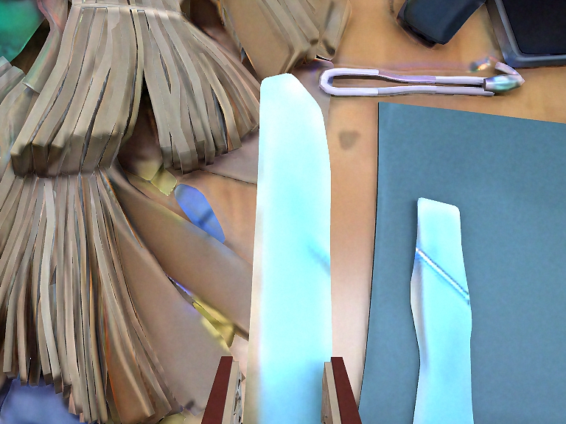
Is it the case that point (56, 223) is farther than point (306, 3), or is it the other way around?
point (306, 3)

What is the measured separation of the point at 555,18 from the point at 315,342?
298 mm

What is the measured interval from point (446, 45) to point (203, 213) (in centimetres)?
21.2

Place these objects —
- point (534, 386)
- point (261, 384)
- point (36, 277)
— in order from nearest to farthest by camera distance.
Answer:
point (261, 384) < point (36, 277) < point (534, 386)

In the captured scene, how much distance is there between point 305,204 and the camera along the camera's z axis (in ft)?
0.529

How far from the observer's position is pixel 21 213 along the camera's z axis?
0.219 metres

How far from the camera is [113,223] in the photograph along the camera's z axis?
0.224 m

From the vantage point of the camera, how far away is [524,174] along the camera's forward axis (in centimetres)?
27.6

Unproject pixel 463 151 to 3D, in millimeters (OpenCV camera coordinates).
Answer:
(117, -39, 281)

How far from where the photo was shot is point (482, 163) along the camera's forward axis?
0.278 metres

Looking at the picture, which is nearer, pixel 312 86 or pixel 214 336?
pixel 214 336

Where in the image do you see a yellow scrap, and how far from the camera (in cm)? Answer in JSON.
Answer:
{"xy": [169, 180], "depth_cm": 27.1}

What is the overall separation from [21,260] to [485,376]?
0.250 metres

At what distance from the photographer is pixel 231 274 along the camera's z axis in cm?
25.0

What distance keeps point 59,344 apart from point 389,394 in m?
0.168

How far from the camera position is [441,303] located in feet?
0.807

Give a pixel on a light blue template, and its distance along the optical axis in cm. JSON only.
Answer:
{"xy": [441, 358], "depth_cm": 23.6}

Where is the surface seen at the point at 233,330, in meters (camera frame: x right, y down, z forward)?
(-0.028, 0.066, 0.242)

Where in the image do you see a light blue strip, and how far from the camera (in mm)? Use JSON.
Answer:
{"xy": [280, 237], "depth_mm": 157}

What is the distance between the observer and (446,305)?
0.245m
